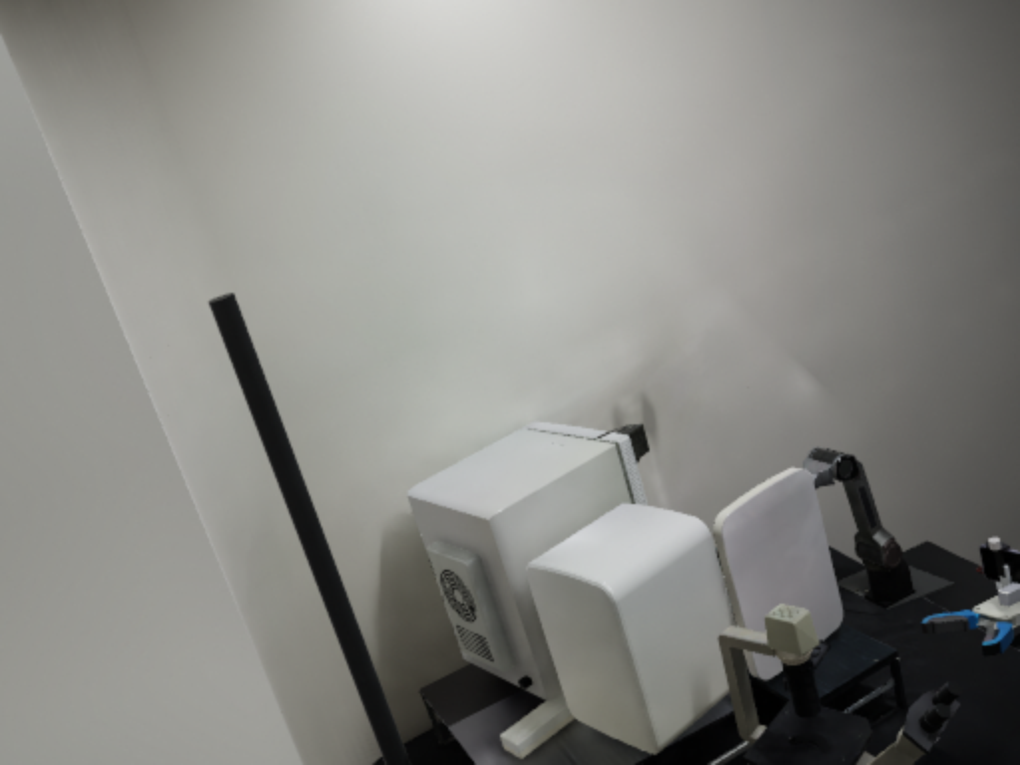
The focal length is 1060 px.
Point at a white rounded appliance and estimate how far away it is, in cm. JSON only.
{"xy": [658, 628], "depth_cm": 193.9}
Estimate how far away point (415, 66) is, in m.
2.294
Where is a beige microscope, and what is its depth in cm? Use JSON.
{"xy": [817, 730], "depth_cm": 190.2}
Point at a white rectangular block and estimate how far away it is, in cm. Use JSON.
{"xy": [538, 728], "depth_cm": 212.8}
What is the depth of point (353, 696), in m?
2.461
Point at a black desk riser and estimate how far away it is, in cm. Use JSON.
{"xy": [841, 660], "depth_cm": 212.1}
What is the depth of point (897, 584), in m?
2.499
